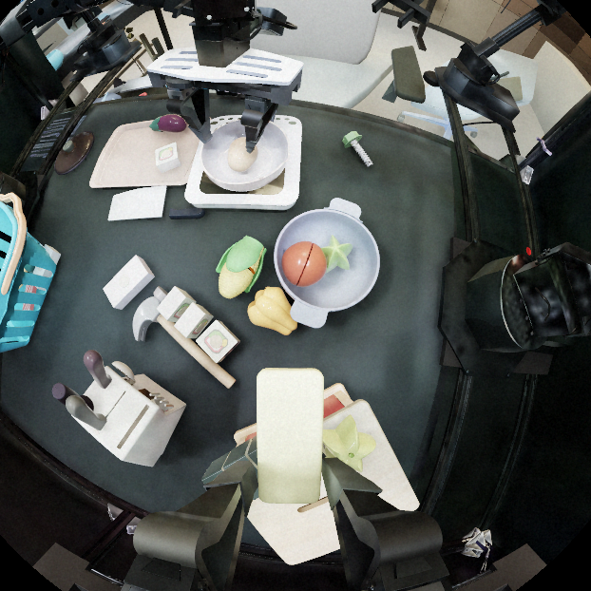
**Question:** The spot at <150, 325> is how far from the camera?
**Answer:** about 321 millimeters

**Question:** What depth would a depth sensor at the camera report for the flat white slab at <123, 202>?
**Answer:** about 344 millimeters

**Question:** So how far is the teal basket at <11, 298> from the flat white slab at <123, 202>?
**Answer:** about 239 millimeters

**Question:** what is distance of the spot at <47, 389> to the camera
**Answer:** about 292 millimeters

**Question:** What's the z-distance of the teal basket at <11, 298> from the camera?
**Answer:** about 228 millimeters

**Question:** Tell me the distance between the camera and the spot at <39, 407>.
**Answer:** about 285 millimeters

